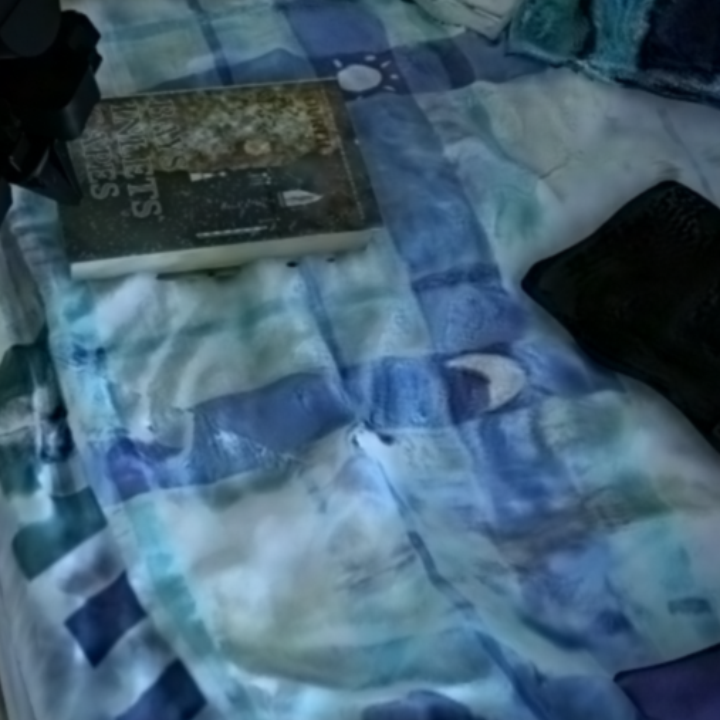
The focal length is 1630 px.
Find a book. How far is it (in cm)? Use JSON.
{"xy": [186, 151], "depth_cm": 126.3}
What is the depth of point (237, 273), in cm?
126.5
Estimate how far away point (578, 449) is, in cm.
120.7
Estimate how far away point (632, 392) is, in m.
1.25
